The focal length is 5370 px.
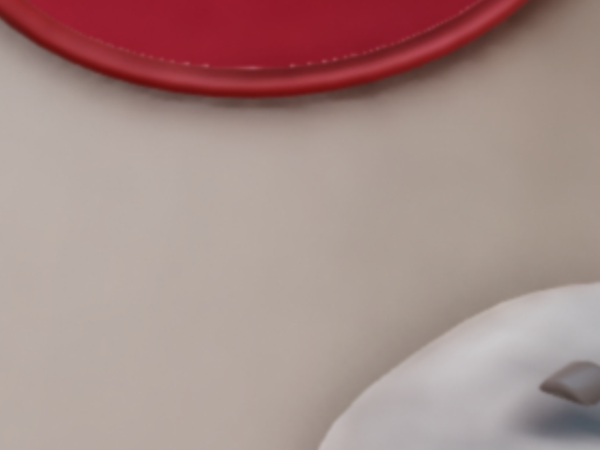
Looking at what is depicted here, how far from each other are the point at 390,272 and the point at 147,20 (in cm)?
5.2

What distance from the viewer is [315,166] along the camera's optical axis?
680 millimetres

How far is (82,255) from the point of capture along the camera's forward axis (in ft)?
2.204

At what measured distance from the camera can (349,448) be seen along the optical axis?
0.627 m

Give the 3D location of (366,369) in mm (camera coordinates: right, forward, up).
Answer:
(8, 657, -18)

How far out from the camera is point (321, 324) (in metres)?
0.663

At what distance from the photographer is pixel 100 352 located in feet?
2.169

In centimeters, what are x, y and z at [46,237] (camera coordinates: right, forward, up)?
(-3.2, 67.4, -0.2)

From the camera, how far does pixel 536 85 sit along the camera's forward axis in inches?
27.10

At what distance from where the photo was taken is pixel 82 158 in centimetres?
68.3

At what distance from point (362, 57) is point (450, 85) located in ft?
0.039

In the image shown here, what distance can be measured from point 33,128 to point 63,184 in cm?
1.1

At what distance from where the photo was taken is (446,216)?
2.211ft

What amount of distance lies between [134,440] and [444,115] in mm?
65

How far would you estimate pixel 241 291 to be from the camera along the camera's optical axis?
667 mm

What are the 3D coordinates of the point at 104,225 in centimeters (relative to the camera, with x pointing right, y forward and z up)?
(-2.5, 67.5, 0.0)

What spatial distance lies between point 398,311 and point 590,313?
40 mm

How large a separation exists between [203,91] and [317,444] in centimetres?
5.9
